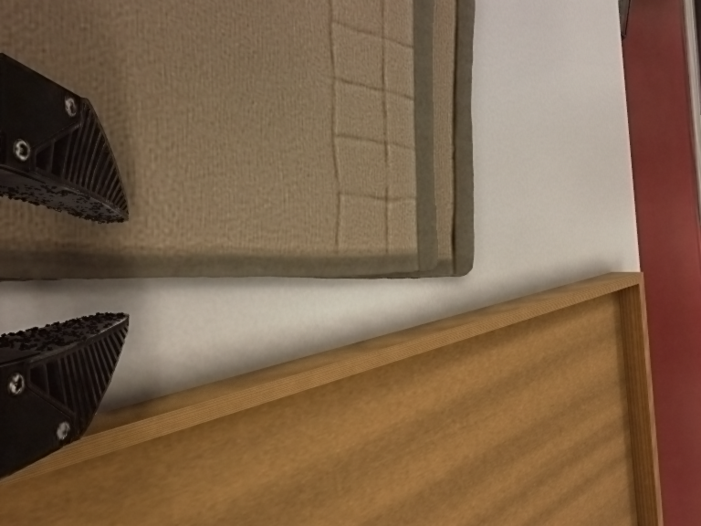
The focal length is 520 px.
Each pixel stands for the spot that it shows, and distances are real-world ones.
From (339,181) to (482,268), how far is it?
12.9 centimetres

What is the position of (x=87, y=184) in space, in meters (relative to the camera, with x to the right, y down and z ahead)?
(-0.077, -0.023, 0.154)

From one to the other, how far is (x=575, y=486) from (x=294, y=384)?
269 mm

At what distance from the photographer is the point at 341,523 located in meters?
0.27

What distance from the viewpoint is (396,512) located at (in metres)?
0.29

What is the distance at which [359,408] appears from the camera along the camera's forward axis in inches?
10.74

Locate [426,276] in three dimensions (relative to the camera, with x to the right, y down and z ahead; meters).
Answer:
(0.045, 0.008, 0.307)

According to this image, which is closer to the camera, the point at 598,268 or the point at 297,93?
the point at 297,93

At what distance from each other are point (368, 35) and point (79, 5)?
0.14m

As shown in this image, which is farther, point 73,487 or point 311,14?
point 311,14

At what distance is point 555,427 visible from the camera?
1.224 feet

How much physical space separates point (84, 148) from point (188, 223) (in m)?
0.07

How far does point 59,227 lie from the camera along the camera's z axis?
0.631 feet

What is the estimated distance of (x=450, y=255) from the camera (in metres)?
0.32

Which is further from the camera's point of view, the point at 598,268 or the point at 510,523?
the point at 598,268

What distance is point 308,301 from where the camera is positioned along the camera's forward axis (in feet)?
0.87

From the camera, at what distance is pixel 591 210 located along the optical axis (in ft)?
1.37

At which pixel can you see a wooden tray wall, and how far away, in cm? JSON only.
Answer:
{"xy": [205, 399], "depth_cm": 21.1}
